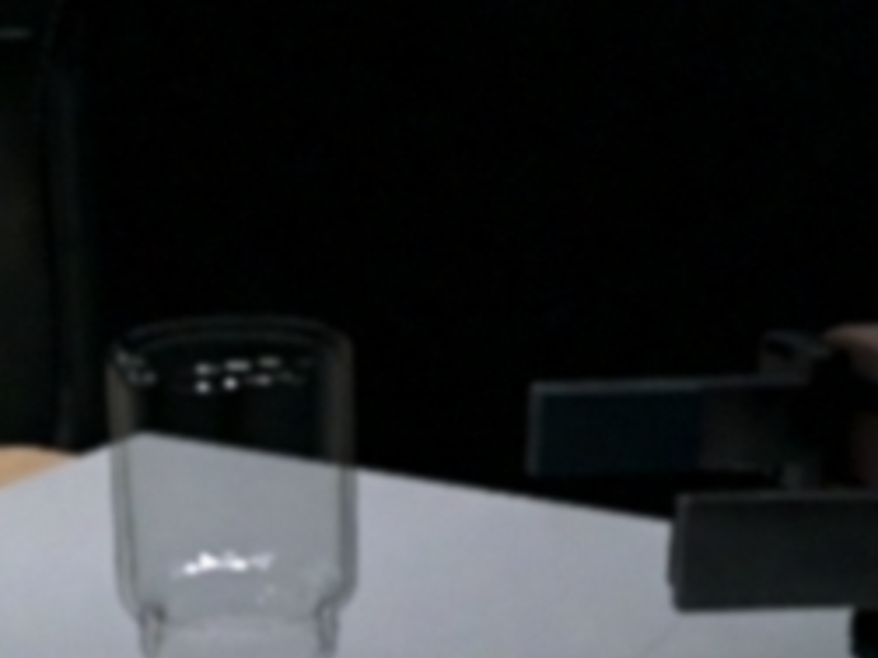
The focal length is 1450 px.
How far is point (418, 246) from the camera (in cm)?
153.6
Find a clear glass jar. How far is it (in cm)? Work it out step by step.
Position in the image: (204, 582)
Edge pixels: (115, 511), (356, 499)
Size in pixels = √((356 - 115)² + (511 - 499)²) = 241 px
True size ≈ 7.2 cm
Depth = focal length · true size / size in pixels = 1450 · 7.2 / 241 = 43.3 cm
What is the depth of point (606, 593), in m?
0.507
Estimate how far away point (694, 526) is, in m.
0.270
